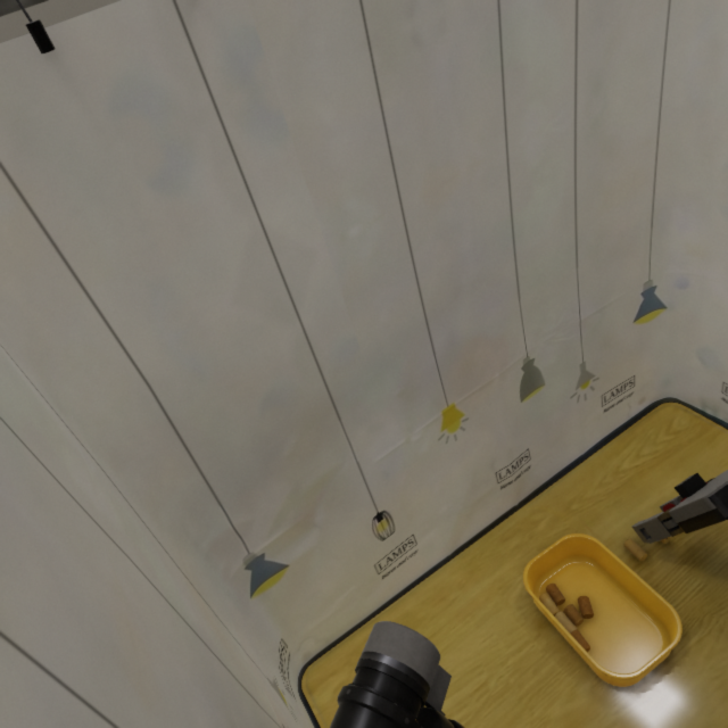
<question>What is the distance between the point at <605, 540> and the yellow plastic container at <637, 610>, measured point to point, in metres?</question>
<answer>Looks like 0.143m.</answer>
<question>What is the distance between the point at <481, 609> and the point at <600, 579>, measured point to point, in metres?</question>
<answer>Looks like 0.226m.</answer>
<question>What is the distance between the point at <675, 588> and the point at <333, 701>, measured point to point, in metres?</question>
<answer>Looks like 0.642m.</answer>
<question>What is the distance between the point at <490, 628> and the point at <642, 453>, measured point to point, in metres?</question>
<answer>Looks like 0.513m.</answer>
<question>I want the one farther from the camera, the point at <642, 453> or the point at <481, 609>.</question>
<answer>Farther: the point at <642, 453></answer>
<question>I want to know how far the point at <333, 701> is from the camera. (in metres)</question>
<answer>Approximately 1.025m.</answer>
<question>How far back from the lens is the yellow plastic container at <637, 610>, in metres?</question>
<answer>Roughly 1.008m.</answer>
